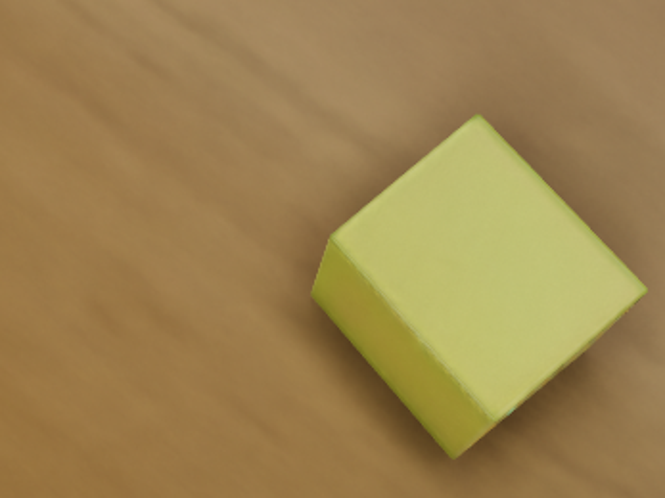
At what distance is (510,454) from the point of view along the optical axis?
0.704 feet

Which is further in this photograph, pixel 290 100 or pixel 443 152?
pixel 290 100

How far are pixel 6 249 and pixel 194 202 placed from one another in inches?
1.23

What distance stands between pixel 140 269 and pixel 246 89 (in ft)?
0.111

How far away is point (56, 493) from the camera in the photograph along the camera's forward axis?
0.705ft

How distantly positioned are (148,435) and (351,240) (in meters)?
0.049

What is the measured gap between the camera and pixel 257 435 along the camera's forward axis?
216mm

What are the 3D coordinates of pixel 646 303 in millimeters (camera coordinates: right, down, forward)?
(48, 8, 219)

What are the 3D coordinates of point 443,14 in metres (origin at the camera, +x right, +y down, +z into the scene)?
(0.018, -0.038, 0.229)

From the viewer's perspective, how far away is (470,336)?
190 mm

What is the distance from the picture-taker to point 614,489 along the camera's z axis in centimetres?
21.3

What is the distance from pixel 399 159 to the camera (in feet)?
0.737

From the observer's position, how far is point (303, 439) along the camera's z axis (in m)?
0.216

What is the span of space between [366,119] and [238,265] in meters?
0.031

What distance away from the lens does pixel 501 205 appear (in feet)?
0.636

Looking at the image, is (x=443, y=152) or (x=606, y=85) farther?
(x=606, y=85)
